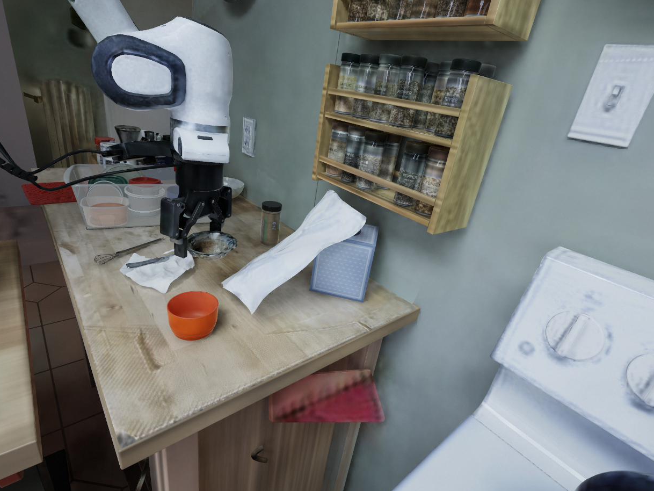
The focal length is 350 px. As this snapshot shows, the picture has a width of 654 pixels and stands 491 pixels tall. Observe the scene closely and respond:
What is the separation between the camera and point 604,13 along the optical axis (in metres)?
0.43

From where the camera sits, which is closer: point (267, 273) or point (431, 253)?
point (267, 273)

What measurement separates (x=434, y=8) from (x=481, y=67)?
4.51 inches

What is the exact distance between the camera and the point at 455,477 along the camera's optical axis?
1.284 feet

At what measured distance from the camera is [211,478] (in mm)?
637

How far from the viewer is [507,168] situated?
548 mm

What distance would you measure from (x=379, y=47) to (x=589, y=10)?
350 millimetres

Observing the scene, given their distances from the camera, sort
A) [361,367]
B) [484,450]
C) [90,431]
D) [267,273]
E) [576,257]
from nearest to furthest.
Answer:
[576,257]
[484,450]
[267,273]
[361,367]
[90,431]

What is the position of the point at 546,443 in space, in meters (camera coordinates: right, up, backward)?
(0.275, -0.249, -0.432)

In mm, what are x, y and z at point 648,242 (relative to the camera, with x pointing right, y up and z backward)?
(407, 4, -437)

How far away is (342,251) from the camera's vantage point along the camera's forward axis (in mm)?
664

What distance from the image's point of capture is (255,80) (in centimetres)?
103.6

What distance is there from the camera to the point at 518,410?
0.46 m

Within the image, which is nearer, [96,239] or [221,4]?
[96,239]

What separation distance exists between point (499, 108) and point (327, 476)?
979 mm

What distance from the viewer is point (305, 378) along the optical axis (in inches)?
24.53

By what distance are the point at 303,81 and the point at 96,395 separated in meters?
1.48
